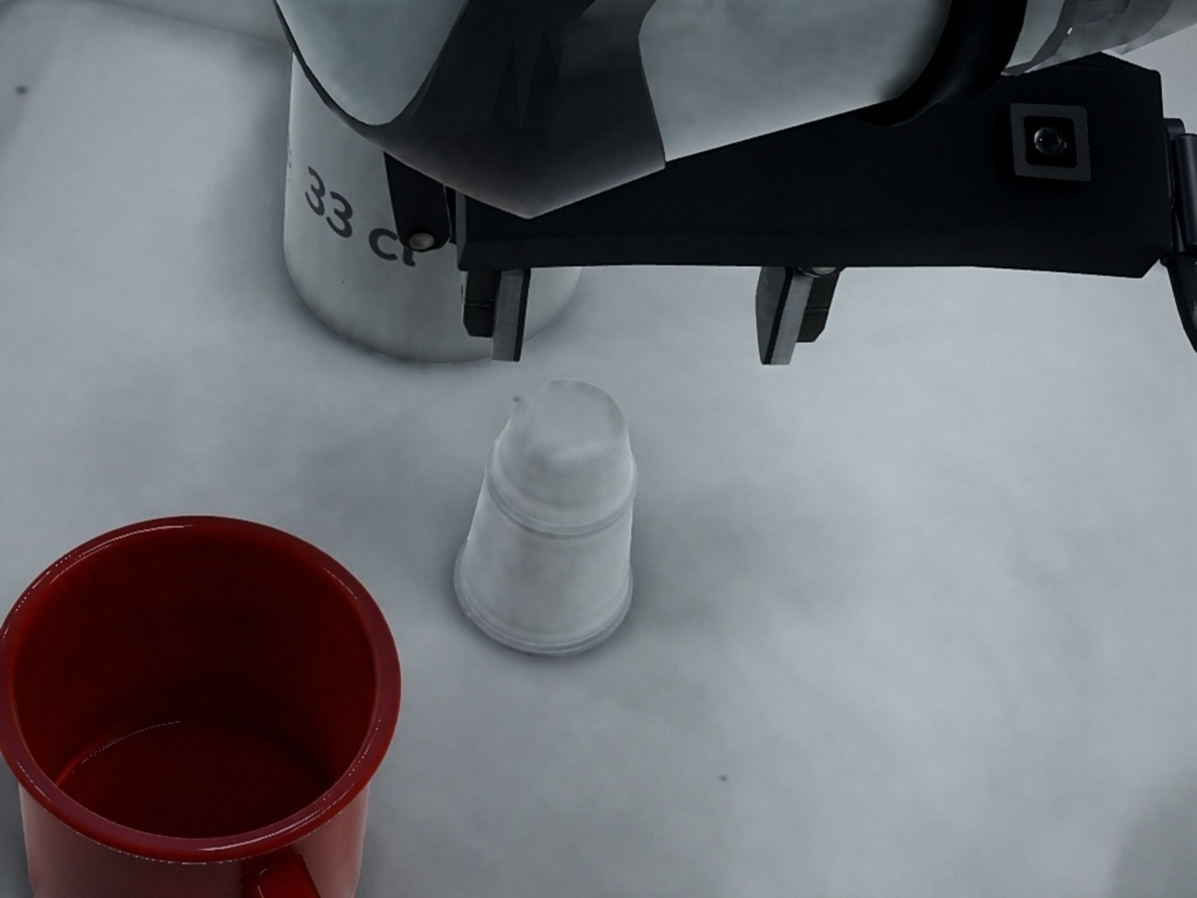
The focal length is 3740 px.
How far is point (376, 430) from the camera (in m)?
0.98
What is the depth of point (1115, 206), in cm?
68.5
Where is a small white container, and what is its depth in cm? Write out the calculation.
Pixel: (535, 526)
Opposite edges: (474, 514), (632, 521)
Size in the image = sqrt((632 - 474)^2 + (521 - 514)^2) = 158 px
True size: about 3.9 cm
Distance = focal length * true size / size in the image = 3740 * 3.9 / 158 = 92.3 cm
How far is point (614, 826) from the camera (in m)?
0.92
